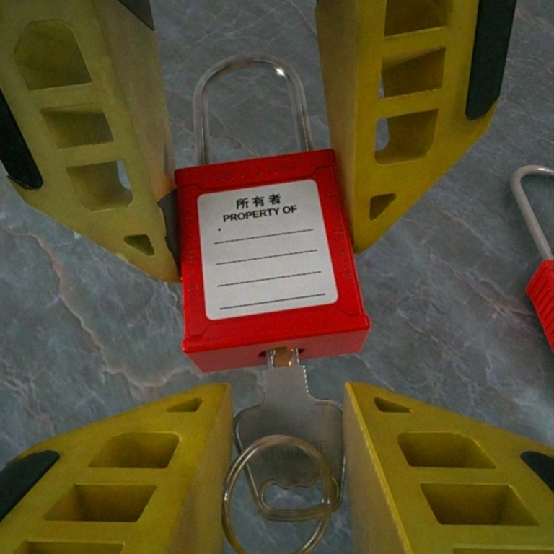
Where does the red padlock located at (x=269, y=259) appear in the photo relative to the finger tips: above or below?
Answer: above
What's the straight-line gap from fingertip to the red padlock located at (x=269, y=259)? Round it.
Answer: ~0.03 meters
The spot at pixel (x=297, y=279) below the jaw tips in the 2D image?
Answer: no
